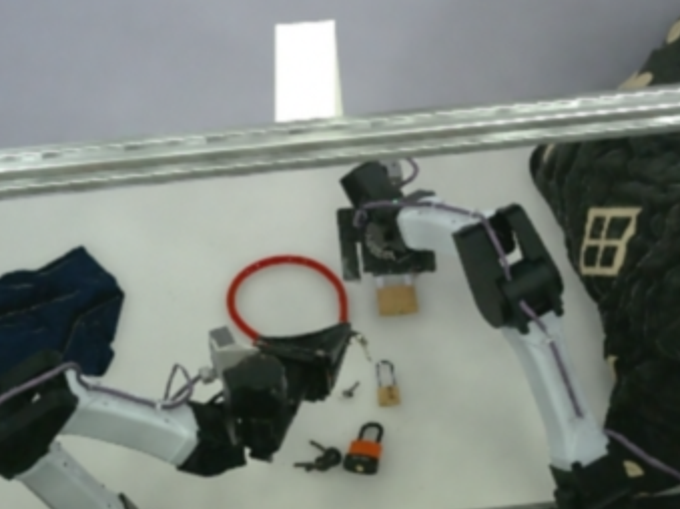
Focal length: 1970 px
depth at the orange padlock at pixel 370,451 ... 9 feet
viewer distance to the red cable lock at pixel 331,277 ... 9 feet
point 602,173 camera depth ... 9 feet
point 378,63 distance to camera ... 10 feet
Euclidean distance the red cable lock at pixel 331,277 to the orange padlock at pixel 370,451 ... 1 foot
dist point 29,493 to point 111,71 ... 2 feet
